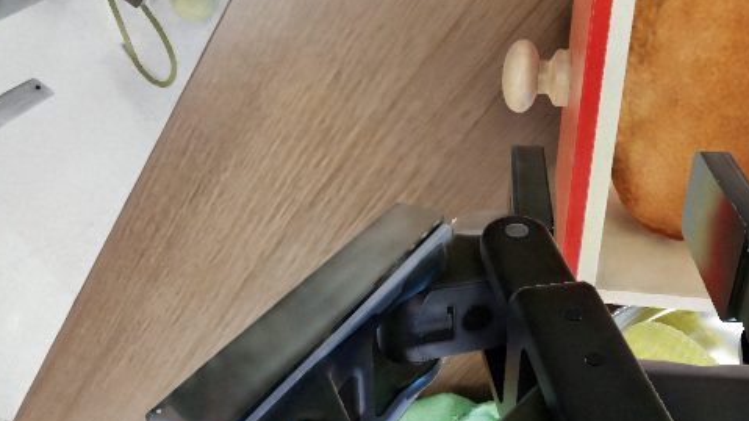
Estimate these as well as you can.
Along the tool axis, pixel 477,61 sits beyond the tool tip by 12 centimetres.
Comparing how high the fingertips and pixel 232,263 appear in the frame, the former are higher.
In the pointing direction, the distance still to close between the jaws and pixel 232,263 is 13 centimetres.
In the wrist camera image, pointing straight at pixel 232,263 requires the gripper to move down.
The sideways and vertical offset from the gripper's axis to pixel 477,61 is 3 centimetres to the left and 1 centimetre down.
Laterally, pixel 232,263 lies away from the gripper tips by 15 centimetres to the left.
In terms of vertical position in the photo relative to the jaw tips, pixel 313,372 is further down.
